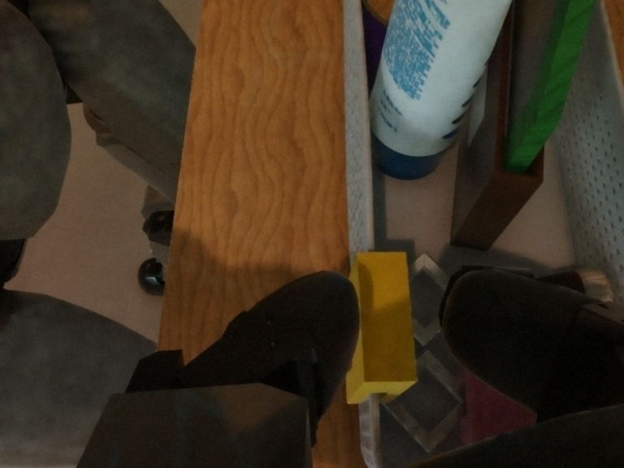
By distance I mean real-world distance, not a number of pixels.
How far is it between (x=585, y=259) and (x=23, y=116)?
0.891ft

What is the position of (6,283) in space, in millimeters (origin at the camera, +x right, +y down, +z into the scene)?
(-514, 84, 1046)

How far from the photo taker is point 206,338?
0.25 m

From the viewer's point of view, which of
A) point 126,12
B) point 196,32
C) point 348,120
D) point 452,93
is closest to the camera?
point 452,93

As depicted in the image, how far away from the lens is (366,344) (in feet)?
0.54

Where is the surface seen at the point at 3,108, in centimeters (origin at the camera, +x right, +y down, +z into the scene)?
(-14.9, -6.1, 30.1)

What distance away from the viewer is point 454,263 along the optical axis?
257 mm

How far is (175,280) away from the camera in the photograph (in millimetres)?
255

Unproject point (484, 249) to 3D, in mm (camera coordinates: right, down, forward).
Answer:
(72, 7, 258)

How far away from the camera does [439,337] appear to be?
0.806 ft

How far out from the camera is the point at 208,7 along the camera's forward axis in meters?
0.31

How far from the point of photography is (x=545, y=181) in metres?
0.27

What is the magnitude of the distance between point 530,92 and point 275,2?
163 millimetres

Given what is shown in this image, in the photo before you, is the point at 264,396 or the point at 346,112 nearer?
the point at 264,396

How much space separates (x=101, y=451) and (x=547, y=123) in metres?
0.15

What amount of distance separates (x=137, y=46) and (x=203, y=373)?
36.3 centimetres

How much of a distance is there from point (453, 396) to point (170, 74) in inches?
12.30

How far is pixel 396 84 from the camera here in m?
0.21

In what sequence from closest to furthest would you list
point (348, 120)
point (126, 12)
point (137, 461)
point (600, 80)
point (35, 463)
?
point (137, 461), point (600, 80), point (348, 120), point (35, 463), point (126, 12)

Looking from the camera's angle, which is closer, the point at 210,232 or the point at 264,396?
the point at 264,396

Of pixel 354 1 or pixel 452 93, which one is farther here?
pixel 354 1

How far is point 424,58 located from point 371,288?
0.241 feet

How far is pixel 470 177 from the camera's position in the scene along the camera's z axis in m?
0.24
